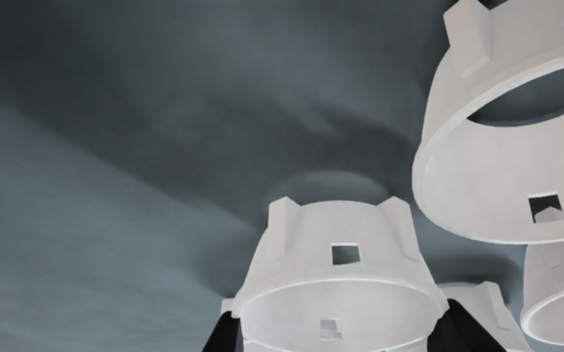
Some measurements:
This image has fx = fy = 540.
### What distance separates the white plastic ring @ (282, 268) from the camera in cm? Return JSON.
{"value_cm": 8.6}

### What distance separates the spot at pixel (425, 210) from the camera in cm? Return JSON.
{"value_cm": 7.2}

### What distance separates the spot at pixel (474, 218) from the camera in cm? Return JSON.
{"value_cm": 7.9}

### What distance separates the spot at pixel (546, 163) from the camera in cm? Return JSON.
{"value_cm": 8.3}

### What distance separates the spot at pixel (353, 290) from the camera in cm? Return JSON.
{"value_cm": 11.5}

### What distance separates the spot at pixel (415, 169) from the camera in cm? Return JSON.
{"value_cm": 6.5}

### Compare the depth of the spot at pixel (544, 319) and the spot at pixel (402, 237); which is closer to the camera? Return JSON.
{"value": "spot at pixel (402, 237)"}

